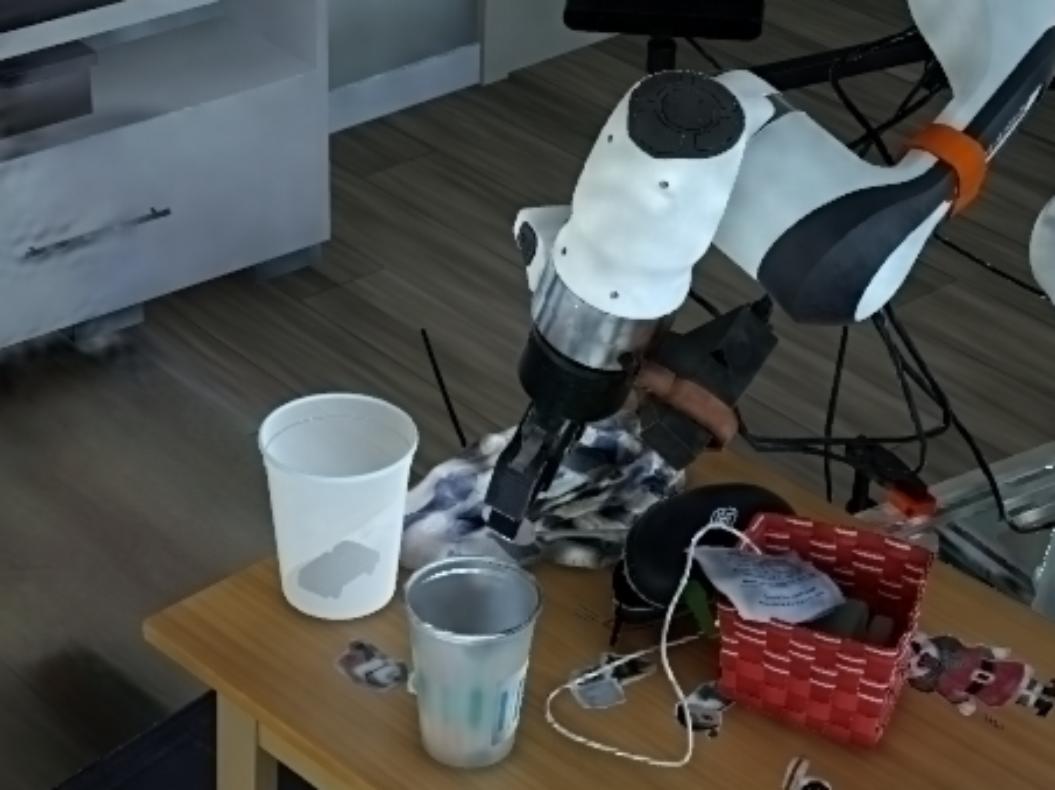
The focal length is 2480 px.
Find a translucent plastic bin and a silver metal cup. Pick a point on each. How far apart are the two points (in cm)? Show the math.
Translucent plastic bin: at (345, 511), depth ≈ 177.3 cm
Silver metal cup: at (462, 660), depth ≈ 163.5 cm
Offset across the image ≈ 12.4 cm
Depth offset = 177.3 - 163.5 = 13.8 cm
Straight-line distance = √(offset across the image² + depth offset²) = √(12.4² + 13.8²) = 18.6 cm
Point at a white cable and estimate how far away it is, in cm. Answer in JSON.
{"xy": [697, 607], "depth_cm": 169.0}
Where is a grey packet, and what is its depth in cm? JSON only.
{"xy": [762, 593], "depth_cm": 170.5}
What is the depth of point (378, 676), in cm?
178.2
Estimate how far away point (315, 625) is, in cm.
183.4
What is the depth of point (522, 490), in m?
1.59
